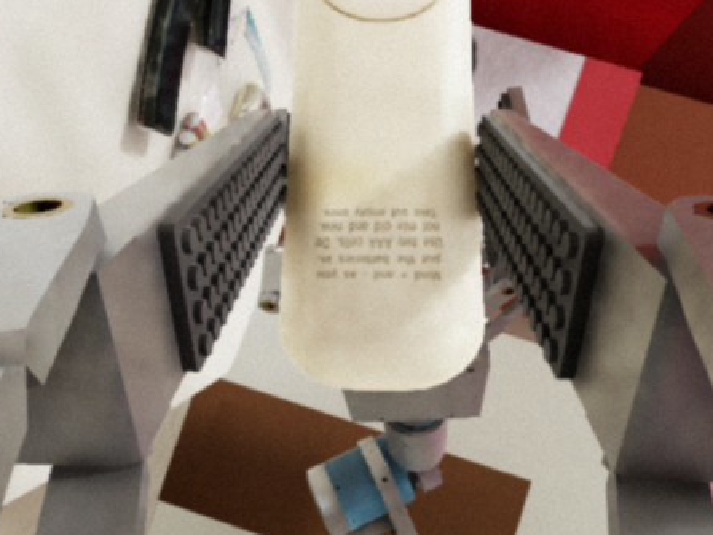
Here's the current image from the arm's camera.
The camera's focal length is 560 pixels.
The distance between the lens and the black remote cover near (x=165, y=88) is 37.3 centimeters.
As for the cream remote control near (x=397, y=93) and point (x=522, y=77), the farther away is point (x=522, y=77).
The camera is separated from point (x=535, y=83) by 98.5 centimeters.
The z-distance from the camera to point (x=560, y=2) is 107.6 centimeters.
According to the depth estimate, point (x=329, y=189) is 12.3 centimeters from the camera.
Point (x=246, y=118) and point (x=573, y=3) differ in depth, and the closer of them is point (x=246, y=118).
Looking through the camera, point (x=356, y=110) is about 12.7 centimeters away.
